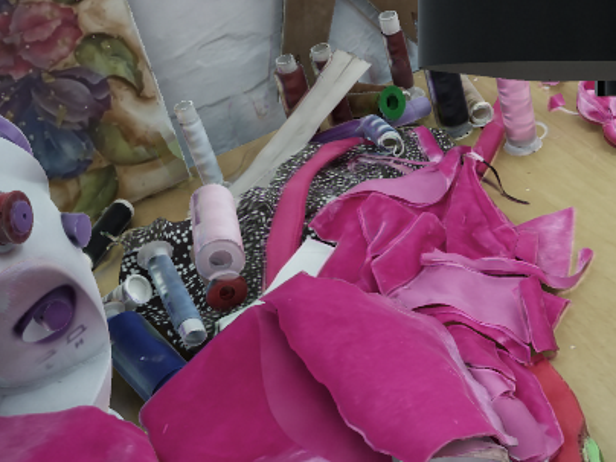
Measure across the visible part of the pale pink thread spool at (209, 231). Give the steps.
Actual size ≈ 2.4 cm
Edge pixels: (192, 235), (239, 226)
Size in pixels = √((239 - 192)² + (235 - 226)²) = 48 px
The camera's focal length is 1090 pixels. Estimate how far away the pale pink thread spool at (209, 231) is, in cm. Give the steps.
Depth = focal length · actual size / size in pixels = 1090 · 2.4 / 48 = 54.5 cm
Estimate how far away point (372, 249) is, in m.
0.54
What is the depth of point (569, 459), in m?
0.44
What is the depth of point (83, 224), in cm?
46.9
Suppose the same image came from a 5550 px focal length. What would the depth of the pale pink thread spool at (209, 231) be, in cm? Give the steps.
Depth = focal length · actual size / size in pixels = 5550 · 2.4 / 48 = 277.5 cm
